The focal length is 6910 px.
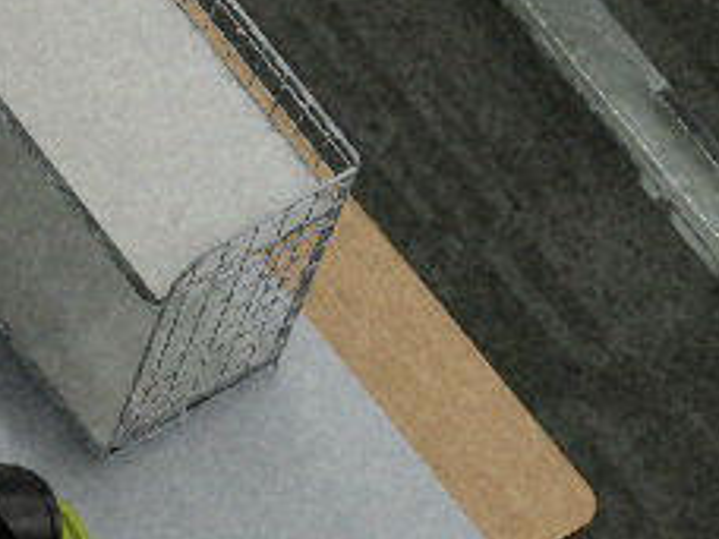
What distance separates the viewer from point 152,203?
14.855 feet

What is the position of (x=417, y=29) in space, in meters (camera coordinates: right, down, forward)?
(0.048, -0.198, 5.702)

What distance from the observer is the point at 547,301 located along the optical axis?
5583 millimetres

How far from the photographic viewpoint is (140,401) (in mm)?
4666

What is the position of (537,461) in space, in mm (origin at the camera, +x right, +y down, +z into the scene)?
(122, 132, 4752)

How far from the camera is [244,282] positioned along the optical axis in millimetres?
4714

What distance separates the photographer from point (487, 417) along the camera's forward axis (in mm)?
4762

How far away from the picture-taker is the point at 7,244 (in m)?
4.71

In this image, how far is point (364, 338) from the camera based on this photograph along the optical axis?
15.667 feet

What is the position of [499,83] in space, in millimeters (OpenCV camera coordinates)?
(115, -153, 5691)

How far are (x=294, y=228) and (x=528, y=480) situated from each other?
32.1 cm

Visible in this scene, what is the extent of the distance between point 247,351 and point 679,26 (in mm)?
1141

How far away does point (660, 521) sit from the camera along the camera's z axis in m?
5.49

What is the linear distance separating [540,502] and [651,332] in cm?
86.8

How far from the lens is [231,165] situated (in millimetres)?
4556

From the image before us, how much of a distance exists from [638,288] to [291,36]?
35.5 centimetres

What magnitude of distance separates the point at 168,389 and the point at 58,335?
83mm
